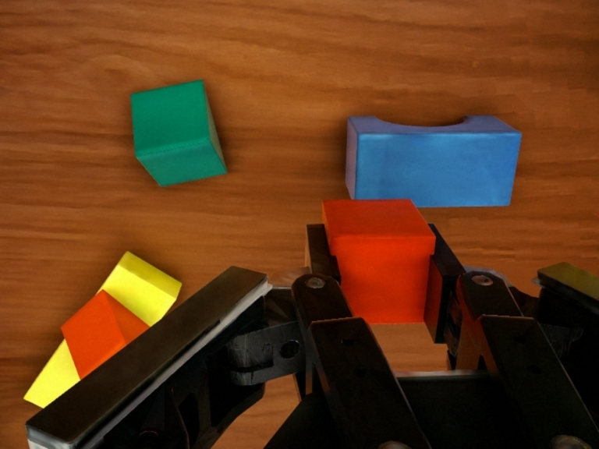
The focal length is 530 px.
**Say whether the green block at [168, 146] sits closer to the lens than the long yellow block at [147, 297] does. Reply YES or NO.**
YES

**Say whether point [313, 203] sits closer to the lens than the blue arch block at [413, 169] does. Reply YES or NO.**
NO

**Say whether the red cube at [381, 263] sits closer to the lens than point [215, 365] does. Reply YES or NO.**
NO

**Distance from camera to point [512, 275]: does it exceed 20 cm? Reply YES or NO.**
YES

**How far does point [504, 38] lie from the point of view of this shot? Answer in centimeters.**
20.7 cm

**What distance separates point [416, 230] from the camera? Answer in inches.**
5.9 in

